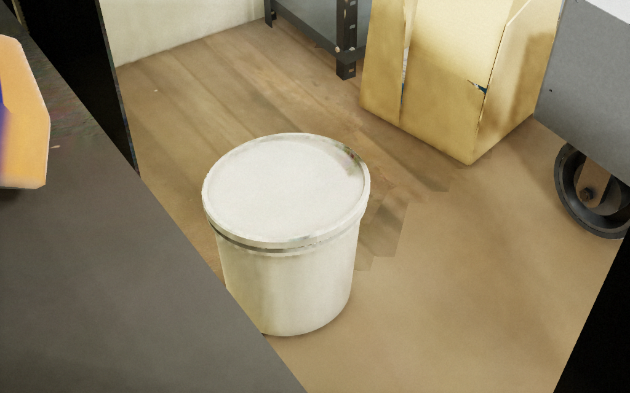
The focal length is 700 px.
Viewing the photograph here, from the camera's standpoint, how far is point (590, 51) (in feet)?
2.810

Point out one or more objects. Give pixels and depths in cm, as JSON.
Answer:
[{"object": "white pail", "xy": [312, 203], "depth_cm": 85.4}]

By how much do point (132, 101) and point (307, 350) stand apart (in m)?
0.654

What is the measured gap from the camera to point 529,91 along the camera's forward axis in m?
1.260

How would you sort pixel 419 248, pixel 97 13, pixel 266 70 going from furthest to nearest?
pixel 266 70 > pixel 419 248 > pixel 97 13

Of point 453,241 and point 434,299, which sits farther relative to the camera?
point 453,241

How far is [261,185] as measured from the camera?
0.877 metres

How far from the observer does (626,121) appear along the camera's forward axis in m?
0.850

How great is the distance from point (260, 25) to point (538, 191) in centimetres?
72.4

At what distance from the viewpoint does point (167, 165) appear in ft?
3.984

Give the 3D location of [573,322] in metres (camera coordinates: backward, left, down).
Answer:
(-0.982, -0.362, 0.177)

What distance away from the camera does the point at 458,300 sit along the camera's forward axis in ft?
3.310

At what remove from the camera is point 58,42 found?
1.060 meters

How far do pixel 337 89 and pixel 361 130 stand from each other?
135 mm

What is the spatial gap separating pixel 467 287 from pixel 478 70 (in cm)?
34.1

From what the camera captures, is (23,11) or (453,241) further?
(23,11)

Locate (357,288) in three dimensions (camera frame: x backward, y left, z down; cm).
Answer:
(-102.4, -6.2, 13.4)

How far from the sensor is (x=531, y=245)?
3.565ft
